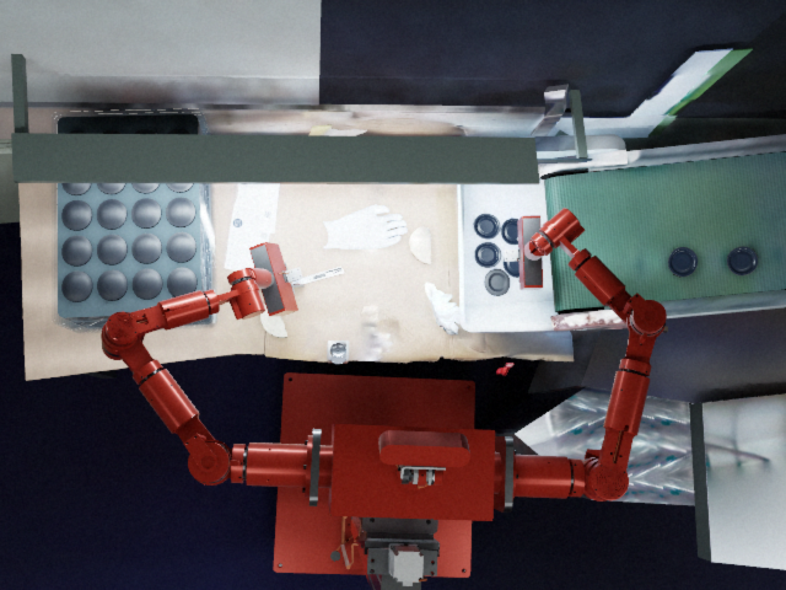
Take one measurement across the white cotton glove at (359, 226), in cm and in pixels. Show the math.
Physical size ~ 18.7 cm
Edges: (325, 226), (401, 226)
Apparent size = 401 - 325 = 76 px
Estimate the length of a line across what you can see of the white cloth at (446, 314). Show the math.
Physical size ~ 11.4 cm
Edges: (439, 290), (453, 334)
Apparent size = sqrt((453 - 439)**2 + (334 - 290)**2) = 46 px
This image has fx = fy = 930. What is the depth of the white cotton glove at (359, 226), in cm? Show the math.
Depth = focal length * physical size / apparent size = 930 * 18.7 / 76 = 228.8 cm
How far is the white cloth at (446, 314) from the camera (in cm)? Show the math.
Depth = focal length * physical size / apparent size = 930 * 11.4 / 46 = 230.5 cm
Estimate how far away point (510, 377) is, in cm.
302.3
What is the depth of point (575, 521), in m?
2.976
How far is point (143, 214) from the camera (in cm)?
200.6
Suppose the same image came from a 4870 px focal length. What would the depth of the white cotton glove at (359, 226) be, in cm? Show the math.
Depth = focal length * physical size / apparent size = 4870 * 18.7 / 76 = 1198.3 cm
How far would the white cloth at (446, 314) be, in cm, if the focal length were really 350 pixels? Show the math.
Depth = focal length * physical size / apparent size = 350 * 11.4 / 46 = 86.7 cm
